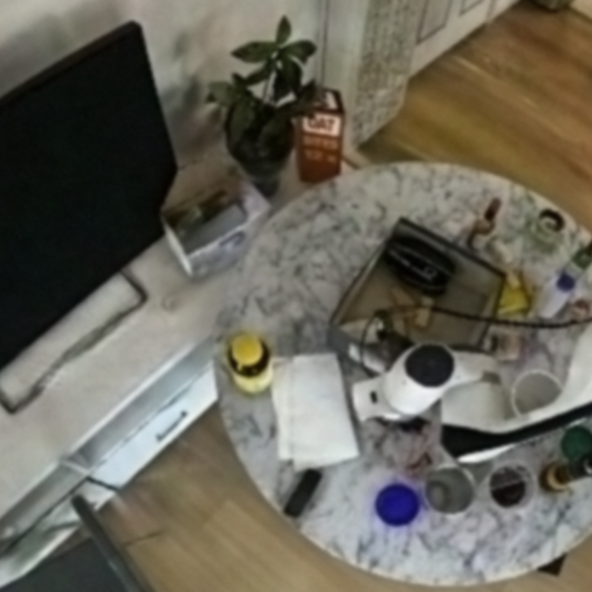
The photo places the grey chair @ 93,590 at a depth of 45.2 inches.
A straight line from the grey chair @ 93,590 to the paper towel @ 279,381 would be 28.7 inches long.
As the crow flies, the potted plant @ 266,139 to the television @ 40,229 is 22.9 inches.
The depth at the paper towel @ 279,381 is 44.3 inches.
